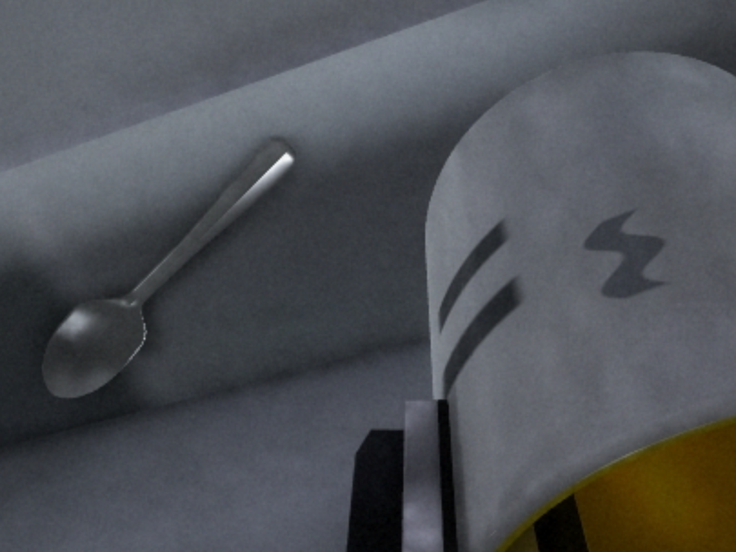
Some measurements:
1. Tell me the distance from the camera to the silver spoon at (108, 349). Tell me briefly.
Somewhere near 30.6 cm.
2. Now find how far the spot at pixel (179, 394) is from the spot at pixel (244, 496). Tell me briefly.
Roughly 7.7 cm.
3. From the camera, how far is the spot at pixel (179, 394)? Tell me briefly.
Depth: 32.8 cm.
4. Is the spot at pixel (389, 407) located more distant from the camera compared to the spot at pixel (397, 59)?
Yes.
